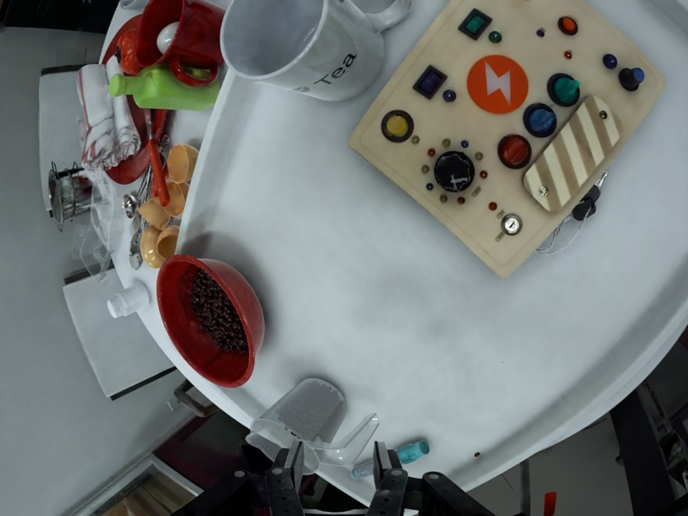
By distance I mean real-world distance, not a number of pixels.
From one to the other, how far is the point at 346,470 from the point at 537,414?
271 millimetres

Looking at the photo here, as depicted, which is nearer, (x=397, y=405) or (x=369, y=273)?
(x=369, y=273)

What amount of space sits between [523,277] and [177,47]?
357mm

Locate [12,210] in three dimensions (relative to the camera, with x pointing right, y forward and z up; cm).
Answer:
(-100.9, 57.9, 14.4)

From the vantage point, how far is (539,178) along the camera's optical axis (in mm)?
168

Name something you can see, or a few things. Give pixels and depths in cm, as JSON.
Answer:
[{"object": "white mug", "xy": [348, 42], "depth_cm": 16.5}, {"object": "red bowl", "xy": [203, 351], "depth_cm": 37.3}, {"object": "metal pot", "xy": [61, 193], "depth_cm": 37.7}, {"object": "clear plastic packaging", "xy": [97, 250], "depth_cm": 46.5}, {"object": "clear measuring jug", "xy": [321, 402], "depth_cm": 30.5}, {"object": "tea towel", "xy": [123, 144], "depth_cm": 34.3}]

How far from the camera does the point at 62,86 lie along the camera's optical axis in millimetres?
565

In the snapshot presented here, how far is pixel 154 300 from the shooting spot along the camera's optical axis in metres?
0.469

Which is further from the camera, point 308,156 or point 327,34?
point 308,156

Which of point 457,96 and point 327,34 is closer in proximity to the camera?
point 327,34

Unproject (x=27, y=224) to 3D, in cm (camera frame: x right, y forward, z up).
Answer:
(-98.3, 63.4, 10.3)

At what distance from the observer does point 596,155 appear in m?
0.146

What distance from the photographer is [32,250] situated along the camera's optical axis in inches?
25.75

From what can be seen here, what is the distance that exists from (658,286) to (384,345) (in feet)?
0.850

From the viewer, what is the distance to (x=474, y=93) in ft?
0.568

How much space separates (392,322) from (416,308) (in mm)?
28

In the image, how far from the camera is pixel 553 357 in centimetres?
22.5

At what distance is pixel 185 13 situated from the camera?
0.194 m
